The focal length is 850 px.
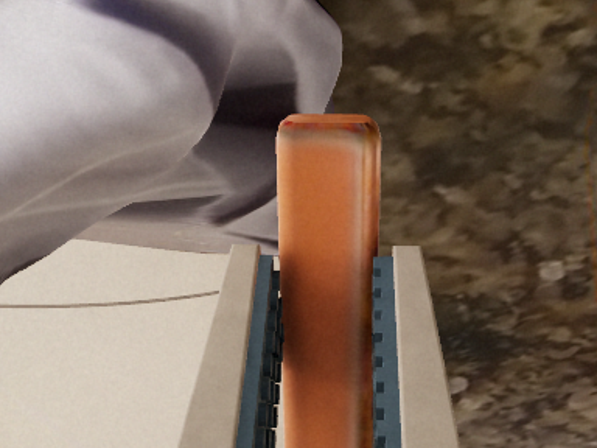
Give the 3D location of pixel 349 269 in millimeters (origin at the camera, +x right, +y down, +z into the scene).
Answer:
(8, 7, 131)

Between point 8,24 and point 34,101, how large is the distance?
0.02m

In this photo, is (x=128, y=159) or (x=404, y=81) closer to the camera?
(x=128, y=159)

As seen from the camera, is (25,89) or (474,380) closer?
(25,89)

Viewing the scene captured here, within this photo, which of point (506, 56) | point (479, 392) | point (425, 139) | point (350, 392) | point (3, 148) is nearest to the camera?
point (350, 392)

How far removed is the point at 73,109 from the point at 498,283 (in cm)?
19.0

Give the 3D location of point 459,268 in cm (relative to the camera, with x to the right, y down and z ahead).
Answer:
(5.9, 1.6, 30.5)

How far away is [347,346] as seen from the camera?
0.14m

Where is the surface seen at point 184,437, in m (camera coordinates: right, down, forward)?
(-0.014, 0.026, 0.104)

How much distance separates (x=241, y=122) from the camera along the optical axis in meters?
0.22

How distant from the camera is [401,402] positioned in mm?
106

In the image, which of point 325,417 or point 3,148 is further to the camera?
point 3,148

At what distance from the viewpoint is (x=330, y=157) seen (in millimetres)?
124

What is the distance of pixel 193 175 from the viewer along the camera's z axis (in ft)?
0.75

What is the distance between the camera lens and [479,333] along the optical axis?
0.33 metres

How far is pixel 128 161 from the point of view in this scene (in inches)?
7.29

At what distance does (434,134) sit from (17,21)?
5.15 inches

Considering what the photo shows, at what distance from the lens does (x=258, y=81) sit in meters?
0.20

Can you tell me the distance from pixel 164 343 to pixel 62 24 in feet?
2.31

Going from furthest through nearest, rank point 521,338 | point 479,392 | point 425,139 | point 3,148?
point 479,392
point 521,338
point 425,139
point 3,148

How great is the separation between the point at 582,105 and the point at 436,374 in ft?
0.55

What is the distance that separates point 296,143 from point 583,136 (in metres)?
0.16

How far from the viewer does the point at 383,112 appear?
10.07 inches
